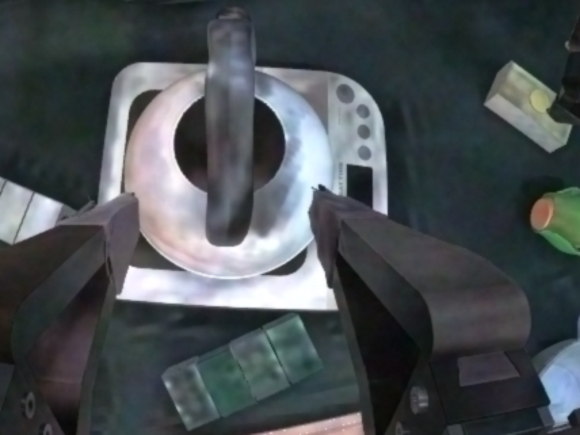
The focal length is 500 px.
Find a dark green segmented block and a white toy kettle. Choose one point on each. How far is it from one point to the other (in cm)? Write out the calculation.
Dark green segmented block: pixel (268, 369), depth ≈ 27.1 cm
White toy kettle: pixel (240, 203), depth ≈ 19.1 cm
Offset in the image plane ≈ 10.5 cm
Depth offset = 27.1 − 19.1 = 8.0 cm
Total distance = √(offset in the image plane² + depth offset²) = √(10.5² + 8.0²) = 13.2 cm
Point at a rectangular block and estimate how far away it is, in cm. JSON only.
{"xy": [525, 98], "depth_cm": 33.1}
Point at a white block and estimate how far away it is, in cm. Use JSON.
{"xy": [15, 213], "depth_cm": 29.4}
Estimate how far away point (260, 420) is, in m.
0.296
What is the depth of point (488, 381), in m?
0.069
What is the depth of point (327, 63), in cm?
36.2
